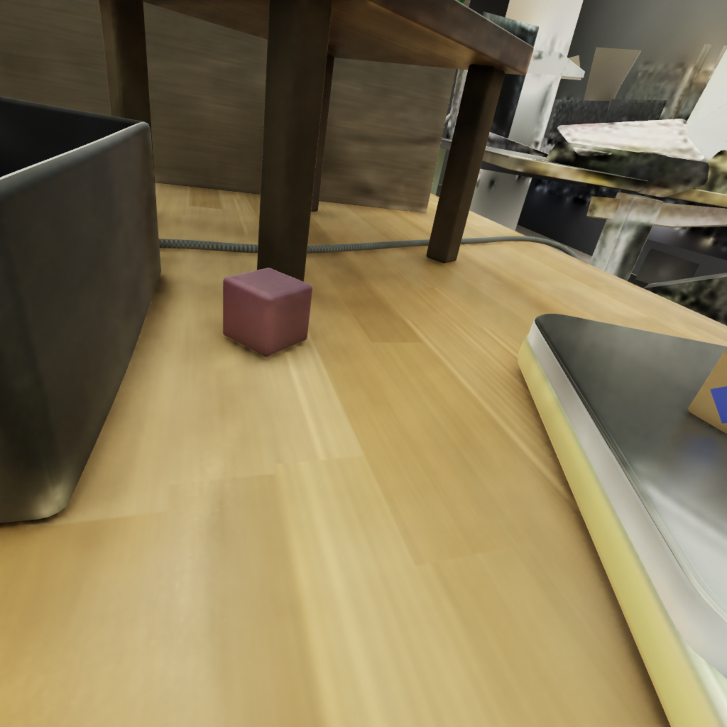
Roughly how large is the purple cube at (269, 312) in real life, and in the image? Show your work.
Real span ≈ 3.4 cm
Endpoints: (222, 312), (310, 312)
Span in pixels = 310 − 222 = 88 px
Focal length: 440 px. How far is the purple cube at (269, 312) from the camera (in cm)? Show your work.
Depth = focal length × real span / span in pixels = 440 × 3.4 / 88 = 17.0 cm
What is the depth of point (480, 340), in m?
0.221
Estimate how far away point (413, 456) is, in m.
0.134
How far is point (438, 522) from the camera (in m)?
0.113
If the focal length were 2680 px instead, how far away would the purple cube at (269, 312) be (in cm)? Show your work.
Depth = focal length × real span / span in pixels = 2680 × 3.4 / 88 = 103.5 cm
